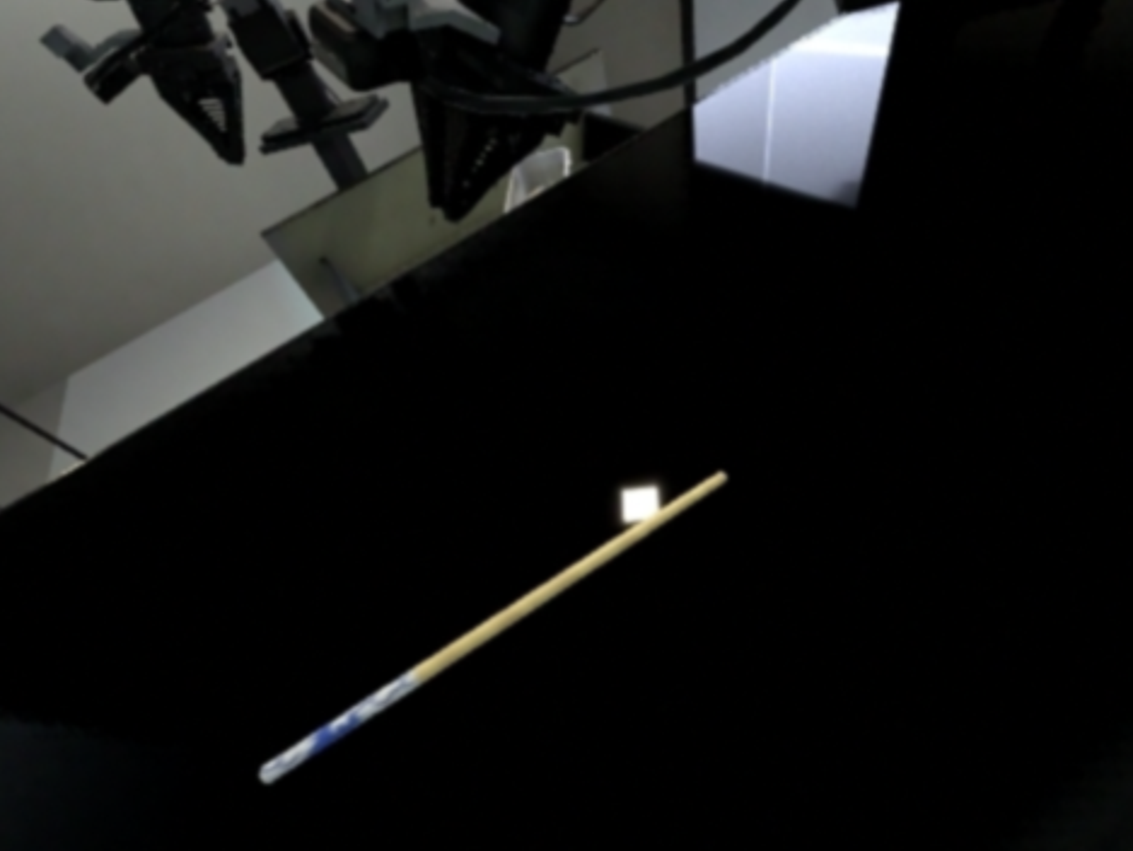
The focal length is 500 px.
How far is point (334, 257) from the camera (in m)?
0.803
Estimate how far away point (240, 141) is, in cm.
51.5
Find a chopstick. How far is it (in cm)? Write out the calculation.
Pixel: (680, 506)
Edge pixels: (261, 778), (724, 475)
Apparent size = √((724 - 261)² + (778 - 475)²) = 553 px
Physical size ≈ 24.2 cm
Depth = focal length · physical size / apparent size = 500 · 24.2 / 553 = 21.9 cm
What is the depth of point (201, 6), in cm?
44.3
